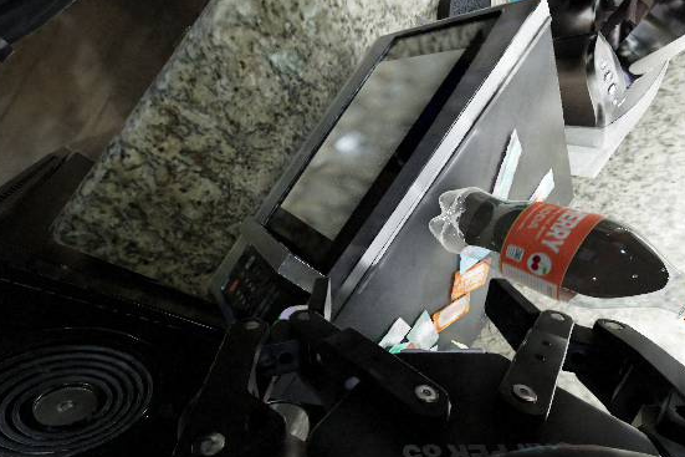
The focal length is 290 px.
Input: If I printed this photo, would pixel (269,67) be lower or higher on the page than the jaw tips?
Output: higher
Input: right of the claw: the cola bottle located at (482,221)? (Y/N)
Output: Y
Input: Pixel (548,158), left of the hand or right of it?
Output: right
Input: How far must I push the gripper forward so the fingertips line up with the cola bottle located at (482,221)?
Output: roughly 10.3 cm
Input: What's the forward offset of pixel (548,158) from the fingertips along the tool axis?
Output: roughly 27.7 cm
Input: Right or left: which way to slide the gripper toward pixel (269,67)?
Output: left
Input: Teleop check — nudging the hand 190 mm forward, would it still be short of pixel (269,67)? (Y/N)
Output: Y
